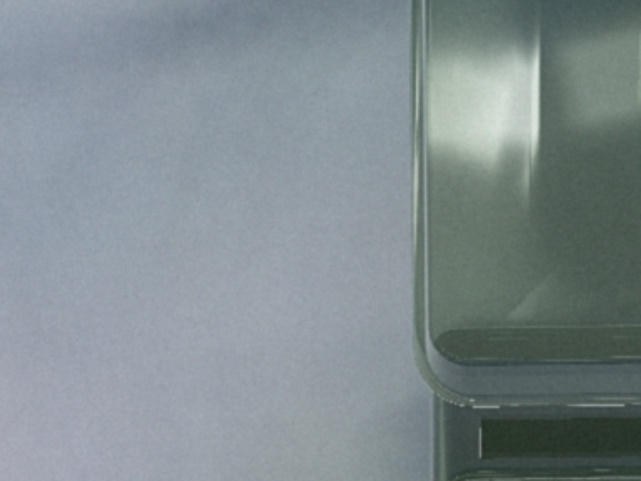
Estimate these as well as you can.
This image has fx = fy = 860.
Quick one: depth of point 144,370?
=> Roughly 0.133 meters.
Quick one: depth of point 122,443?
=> Roughly 0.137 meters.
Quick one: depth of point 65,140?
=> Roughly 0.121 meters.
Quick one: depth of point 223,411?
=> Roughly 0.134 meters.
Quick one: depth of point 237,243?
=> Roughly 0.124 meters.
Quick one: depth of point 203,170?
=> Roughly 0.121 meters.
